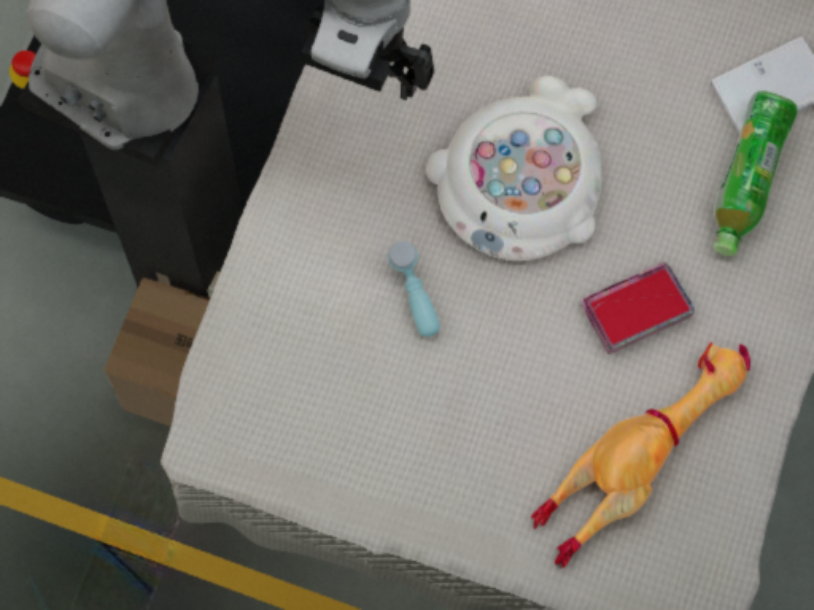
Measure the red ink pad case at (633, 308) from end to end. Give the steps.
True size ≈ 12.6 cm
Edge pixels: (593, 327), (681, 287)
Size in the image = √((681 - 593)² + (327 - 287)²) = 97 px
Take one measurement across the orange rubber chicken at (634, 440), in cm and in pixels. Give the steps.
True size ≈ 7.6 cm
Edge pixels: (616, 422), (661, 466)
Size in the image = √((661 - 616)² + (466 - 422)²) = 63 px
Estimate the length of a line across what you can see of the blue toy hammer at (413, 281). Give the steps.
True size ≈ 12.6 cm
Edge pixels: (397, 241), (435, 333)
Size in the image = √((435 - 397)² + (333 - 241)²) = 100 px
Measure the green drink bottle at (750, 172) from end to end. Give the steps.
True size ≈ 19.4 cm
Edge pixels: (730, 233), (777, 94)
Size in the image = √((777 - 730)² + (233 - 94)²) = 147 px
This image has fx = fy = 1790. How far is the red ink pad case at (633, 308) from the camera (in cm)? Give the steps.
Depth = focal length · true size / size in the image = 1790 · 12.6 / 97 = 232.5 cm
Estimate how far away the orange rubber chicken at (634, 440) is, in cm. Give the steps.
Depth = focal length · true size / size in the image = 1790 · 7.6 / 63 = 215.9 cm
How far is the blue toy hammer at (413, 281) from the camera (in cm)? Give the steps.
Depth = focal length · true size / size in the image = 1790 · 12.6 / 100 = 225.5 cm
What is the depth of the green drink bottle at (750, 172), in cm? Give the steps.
Depth = focal length · true size / size in the image = 1790 · 19.4 / 147 = 236.2 cm
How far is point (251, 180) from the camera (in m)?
2.959
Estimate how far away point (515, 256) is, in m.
2.287
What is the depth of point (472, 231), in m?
2.291
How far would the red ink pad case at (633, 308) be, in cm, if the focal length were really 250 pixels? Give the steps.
Depth = focal length · true size / size in the image = 250 · 12.6 / 97 = 32.5 cm
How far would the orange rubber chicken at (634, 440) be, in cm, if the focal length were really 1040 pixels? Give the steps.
Depth = focal length · true size / size in the image = 1040 · 7.6 / 63 = 125.5 cm
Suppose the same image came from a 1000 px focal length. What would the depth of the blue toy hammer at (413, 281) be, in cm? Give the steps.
Depth = focal length · true size / size in the image = 1000 · 12.6 / 100 = 126.0 cm
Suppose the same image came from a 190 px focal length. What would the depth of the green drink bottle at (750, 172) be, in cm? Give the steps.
Depth = focal length · true size / size in the image = 190 · 19.4 / 147 = 25.1 cm
